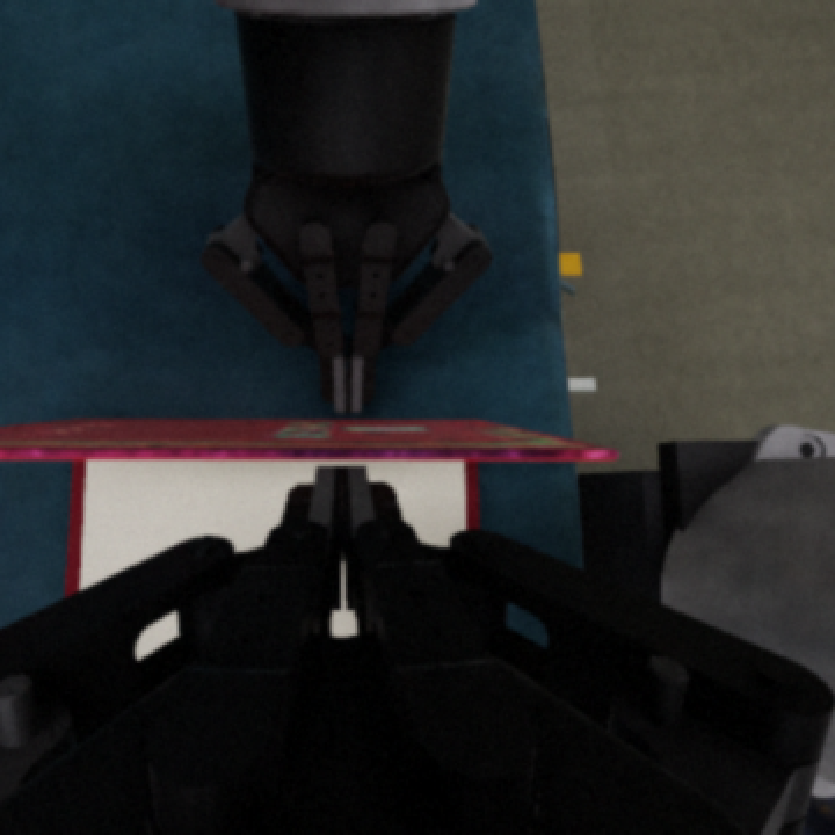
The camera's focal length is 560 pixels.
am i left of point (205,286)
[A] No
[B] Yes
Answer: [A]
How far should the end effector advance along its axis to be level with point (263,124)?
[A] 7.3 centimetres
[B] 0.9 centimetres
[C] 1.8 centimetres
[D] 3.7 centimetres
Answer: [A]
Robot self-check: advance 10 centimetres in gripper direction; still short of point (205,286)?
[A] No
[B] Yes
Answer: [B]
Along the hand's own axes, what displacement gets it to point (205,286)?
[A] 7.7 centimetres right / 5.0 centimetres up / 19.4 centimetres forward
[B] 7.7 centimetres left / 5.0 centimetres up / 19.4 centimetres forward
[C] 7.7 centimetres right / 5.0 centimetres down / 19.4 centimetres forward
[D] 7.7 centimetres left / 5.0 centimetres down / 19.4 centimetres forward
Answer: [B]
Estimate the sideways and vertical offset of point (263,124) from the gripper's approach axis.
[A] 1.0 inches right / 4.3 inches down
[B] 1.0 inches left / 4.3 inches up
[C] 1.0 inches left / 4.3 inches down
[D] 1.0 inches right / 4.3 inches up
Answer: [B]
